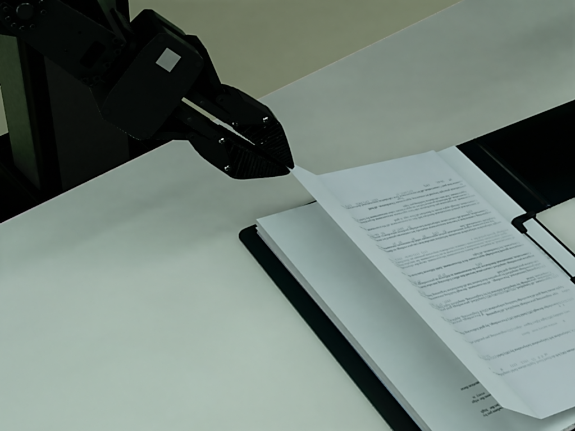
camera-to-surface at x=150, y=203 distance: 1051 mm.
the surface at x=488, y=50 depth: 1232 mm.
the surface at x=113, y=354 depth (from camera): 925 mm.
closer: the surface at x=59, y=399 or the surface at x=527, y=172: The surface at x=59, y=399.
